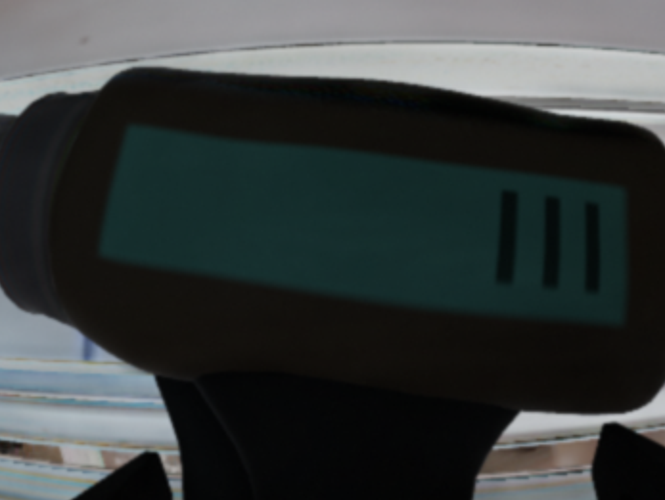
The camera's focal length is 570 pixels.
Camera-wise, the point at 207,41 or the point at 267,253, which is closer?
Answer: The point at 267,253
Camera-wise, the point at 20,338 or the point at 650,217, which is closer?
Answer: The point at 650,217
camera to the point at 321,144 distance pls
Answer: 3.4 inches
